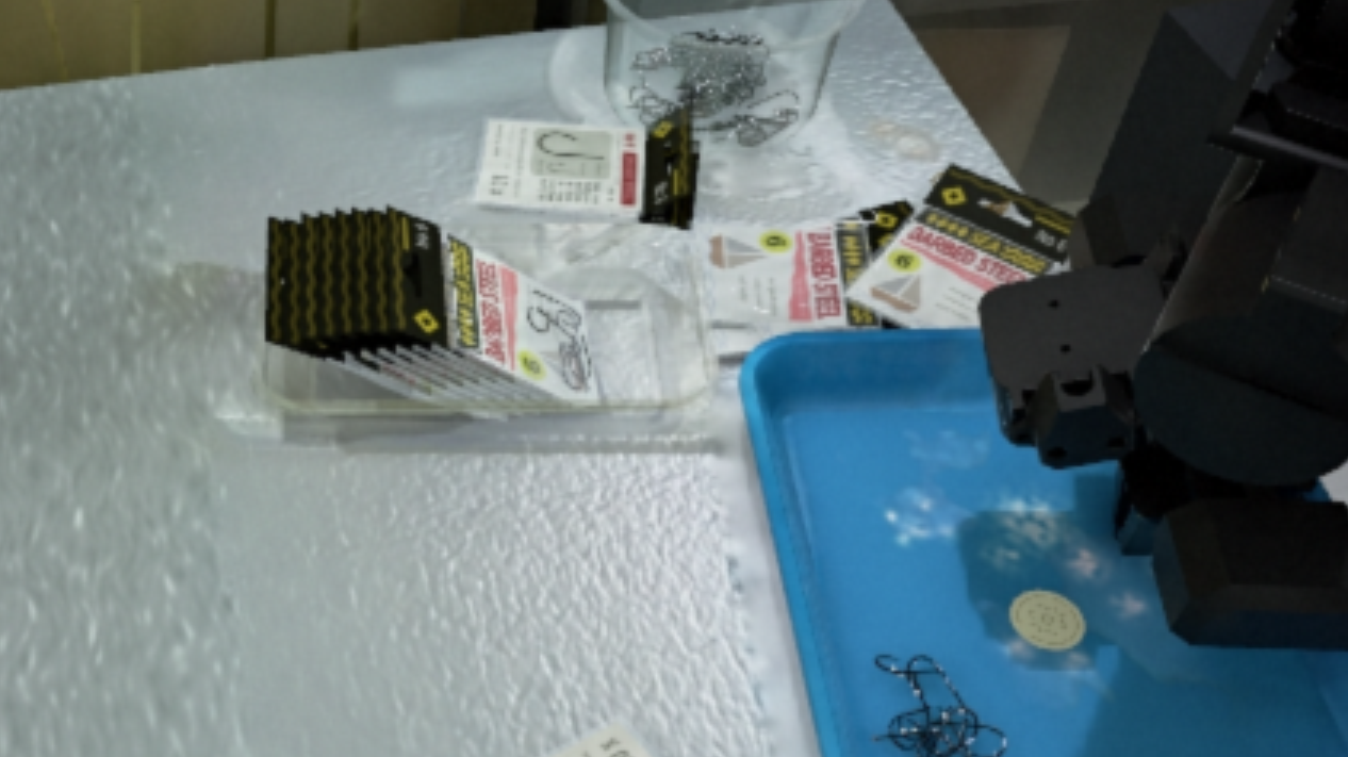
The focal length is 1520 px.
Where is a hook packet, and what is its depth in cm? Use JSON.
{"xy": [503, 170], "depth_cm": 73.9}
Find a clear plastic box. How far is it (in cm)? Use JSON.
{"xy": [675, 324], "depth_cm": 65.8}
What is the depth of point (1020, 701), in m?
0.548
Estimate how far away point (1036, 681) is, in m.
0.553
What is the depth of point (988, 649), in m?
0.562
